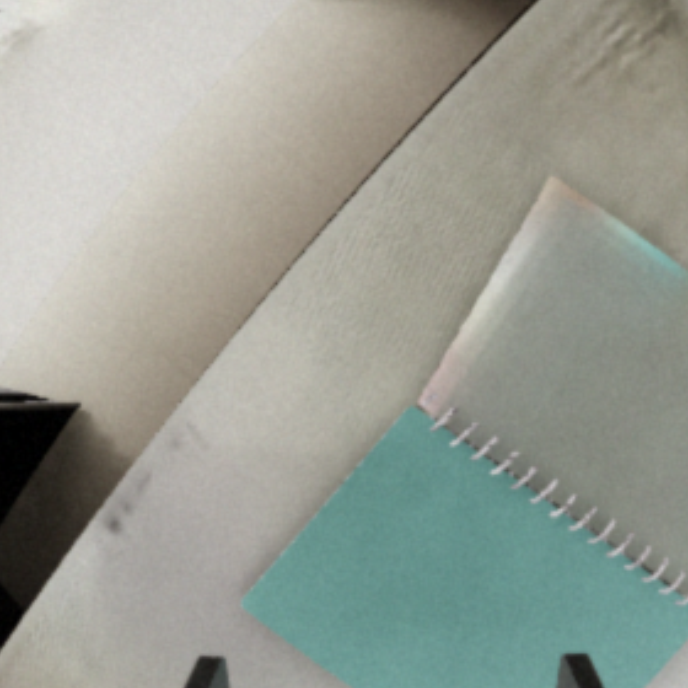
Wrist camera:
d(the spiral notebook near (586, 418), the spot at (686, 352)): 5.8 centimeters.
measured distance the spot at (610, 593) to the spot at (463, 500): 8.3 centimeters.
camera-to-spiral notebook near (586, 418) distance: 27.0 centimeters.
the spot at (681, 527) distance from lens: 25.7 centimeters.
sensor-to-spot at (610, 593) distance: 26.0 centimeters.
